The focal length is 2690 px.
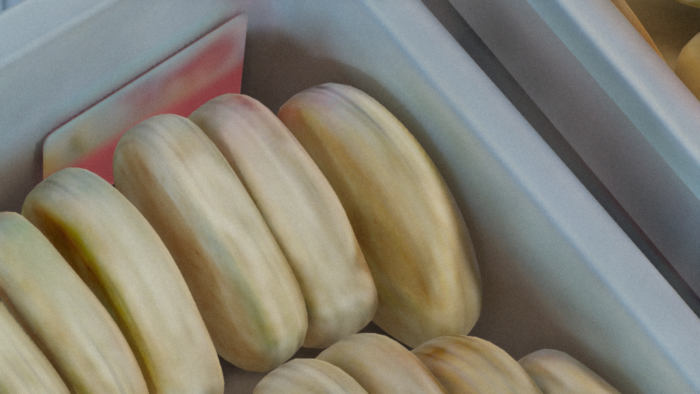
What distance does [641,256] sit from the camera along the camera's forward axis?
0.870 metres

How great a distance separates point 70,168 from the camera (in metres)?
0.900

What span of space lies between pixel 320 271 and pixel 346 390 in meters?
0.053

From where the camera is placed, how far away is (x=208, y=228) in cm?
88.1

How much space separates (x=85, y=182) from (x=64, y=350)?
6.0 centimetres

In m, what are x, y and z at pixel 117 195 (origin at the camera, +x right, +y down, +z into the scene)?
(-0.076, -0.001, 0.879)

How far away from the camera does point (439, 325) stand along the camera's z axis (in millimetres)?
913

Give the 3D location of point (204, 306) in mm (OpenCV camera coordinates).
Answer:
(-50, 38, 928)

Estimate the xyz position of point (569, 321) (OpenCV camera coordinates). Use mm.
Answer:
(73, 41, 896)

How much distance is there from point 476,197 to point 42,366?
0.518ft

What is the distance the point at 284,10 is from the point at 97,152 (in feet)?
0.274

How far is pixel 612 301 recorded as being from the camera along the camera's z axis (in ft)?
2.846

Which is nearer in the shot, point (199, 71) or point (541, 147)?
point (541, 147)

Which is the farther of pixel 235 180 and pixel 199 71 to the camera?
pixel 199 71

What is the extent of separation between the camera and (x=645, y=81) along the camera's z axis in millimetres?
903

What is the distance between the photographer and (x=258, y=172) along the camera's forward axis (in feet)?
2.929

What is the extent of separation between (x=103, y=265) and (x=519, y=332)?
0.502 feet

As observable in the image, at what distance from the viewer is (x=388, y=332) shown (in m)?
0.953

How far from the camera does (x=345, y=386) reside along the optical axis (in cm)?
86.0

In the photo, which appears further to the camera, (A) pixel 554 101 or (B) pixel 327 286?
(A) pixel 554 101

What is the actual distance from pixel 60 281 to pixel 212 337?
0.091 m
